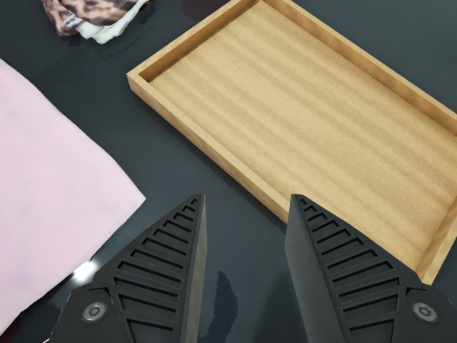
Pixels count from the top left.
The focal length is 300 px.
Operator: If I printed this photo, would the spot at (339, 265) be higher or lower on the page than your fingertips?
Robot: Lower
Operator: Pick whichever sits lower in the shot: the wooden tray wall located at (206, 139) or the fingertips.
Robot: The fingertips
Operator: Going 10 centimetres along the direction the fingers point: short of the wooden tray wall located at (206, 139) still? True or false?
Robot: True
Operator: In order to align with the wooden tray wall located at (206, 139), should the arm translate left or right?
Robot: Left
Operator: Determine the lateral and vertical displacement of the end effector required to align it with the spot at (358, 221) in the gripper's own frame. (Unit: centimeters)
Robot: Right by 11.8 centimetres; down by 10.7 centimetres
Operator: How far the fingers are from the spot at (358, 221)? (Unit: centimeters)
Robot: 20.9 centimetres
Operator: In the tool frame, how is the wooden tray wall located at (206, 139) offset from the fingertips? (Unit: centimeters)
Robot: Left by 2.8 centimetres; down by 3.8 centimetres; forward by 17.1 centimetres
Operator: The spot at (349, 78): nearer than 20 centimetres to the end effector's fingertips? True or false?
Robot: False
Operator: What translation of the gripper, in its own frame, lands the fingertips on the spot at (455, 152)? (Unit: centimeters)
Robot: Right by 24.4 centimetres; down by 6.9 centimetres; forward by 20.7 centimetres
